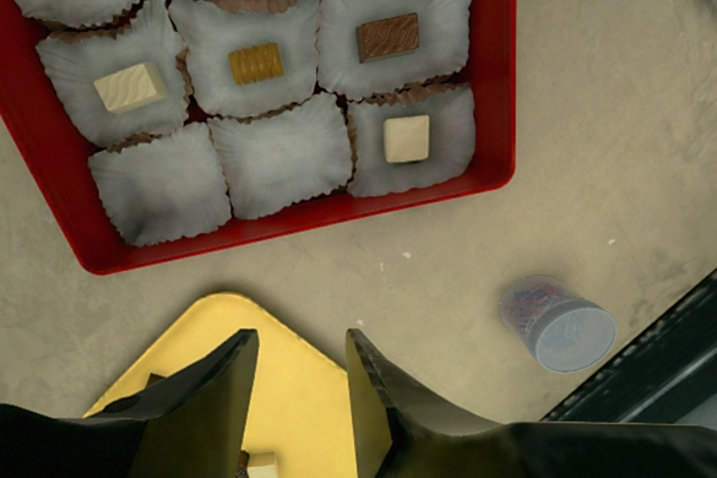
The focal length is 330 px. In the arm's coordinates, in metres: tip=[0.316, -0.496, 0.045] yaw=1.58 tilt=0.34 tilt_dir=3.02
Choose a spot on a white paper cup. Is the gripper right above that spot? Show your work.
White paper cup: at (342, 12)
Going straight down, the gripper lands at: (299, 225)
Gap right in the image ≈ 0.027 m
Gap up in the image ≈ 0.137 m
Image right, in the arm's axes = (cos(yaw), sin(yaw)) = (cos(1.58), sin(1.58)) = (-0.009, 1.000)
Image up, in the arm's axes = (-sin(yaw), cos(yaw)) = (-1.000, -0.009)
Move = gap right * image right + gap up * image up = 0.027 * (-0.009, 1.000) + 0.137 * (-1.000, -0.009) = (-0.137, 0.026) m
Goal = tip + move = (0.316, -0.496) + (-0.137, 0.026) = (0.179, -0.470) m
Length of the move = sqrt((-0.137)^2 + 0.026^2) = 0.139 m
Lined up (within 0.02 m)? 0.139 >= 0.02, so no
